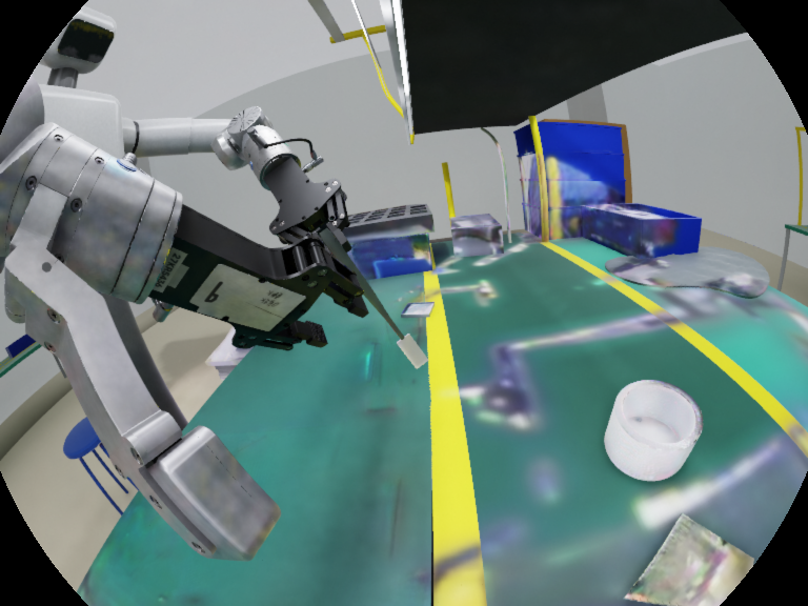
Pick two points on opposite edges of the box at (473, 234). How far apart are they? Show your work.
Real span ≈ 16.0 cm
Edge pixels: (452, 237), (502, 232)
Span in pixels = √((502 - 452)² + (237 - 232)²) = 50 px
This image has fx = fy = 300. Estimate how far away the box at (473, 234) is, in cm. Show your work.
Depth = focal length · real span / span in pixels = 300 · 16.0 / 50 = 96.0 cm
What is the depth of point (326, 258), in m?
0.172
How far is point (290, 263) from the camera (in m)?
0.176
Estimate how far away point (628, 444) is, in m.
0.187
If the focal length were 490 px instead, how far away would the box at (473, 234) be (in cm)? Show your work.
Depth = focal length · real span / span in pixels = 490 · 16.0 / 50 = 156.8 cm
